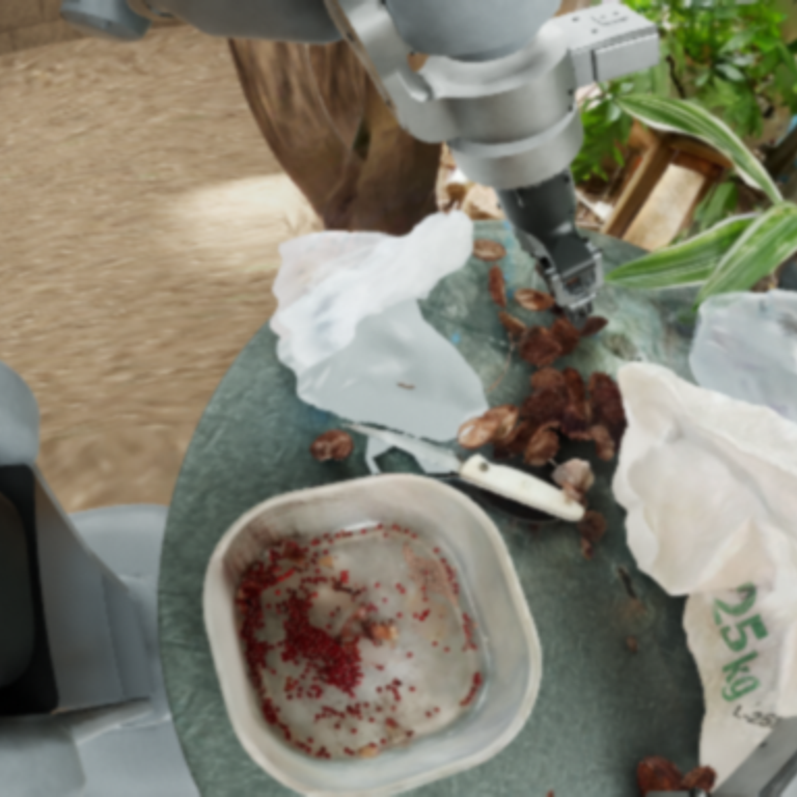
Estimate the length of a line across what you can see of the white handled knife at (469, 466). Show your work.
Physical span ~ 21.1 cm
Opposite edges: (368, 427), (585, 511)
Span in the image = sqrt((585 - 368)**2 + (511 - 427)**2) = 233 px
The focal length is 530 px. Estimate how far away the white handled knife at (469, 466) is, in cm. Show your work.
Distance from the camera = focal length * physical span / span in the image = 530 * 21.1 / 233 = 48.0 cm
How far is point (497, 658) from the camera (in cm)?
38.1
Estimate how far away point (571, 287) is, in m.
0.372
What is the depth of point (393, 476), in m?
0.371
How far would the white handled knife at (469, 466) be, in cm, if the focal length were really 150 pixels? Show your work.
Distance from the camera = focal length * physical span / span in the image = 150 * 21.1 / 233 = 13.6 cm
